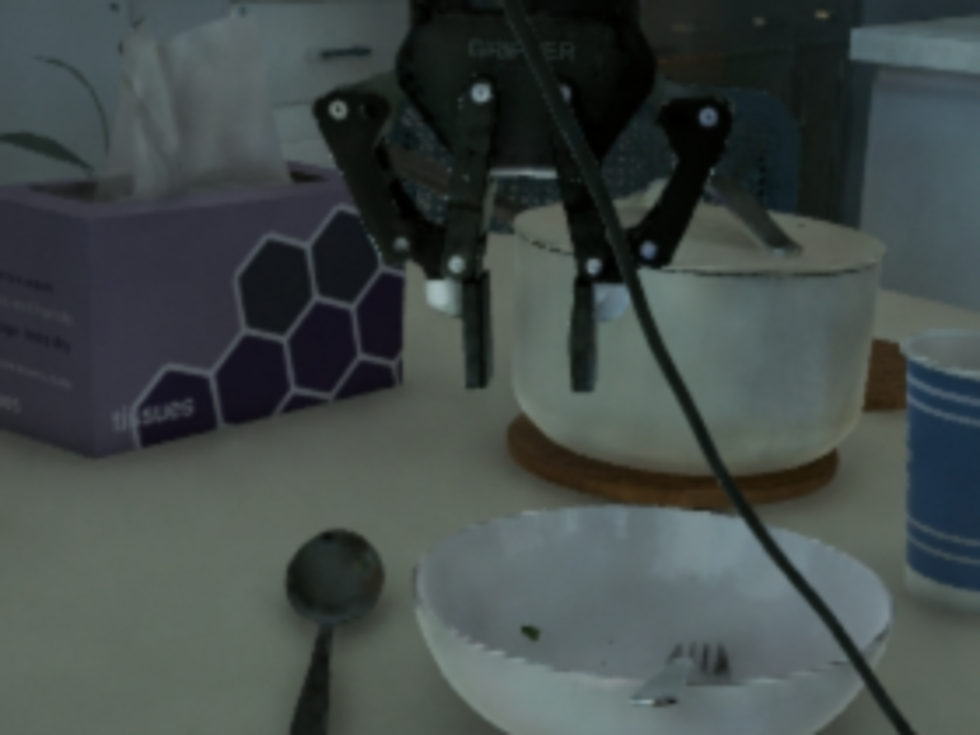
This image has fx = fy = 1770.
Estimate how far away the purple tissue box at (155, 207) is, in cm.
93.1
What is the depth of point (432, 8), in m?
0.551
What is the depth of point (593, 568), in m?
0.726
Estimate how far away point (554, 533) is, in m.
0.722
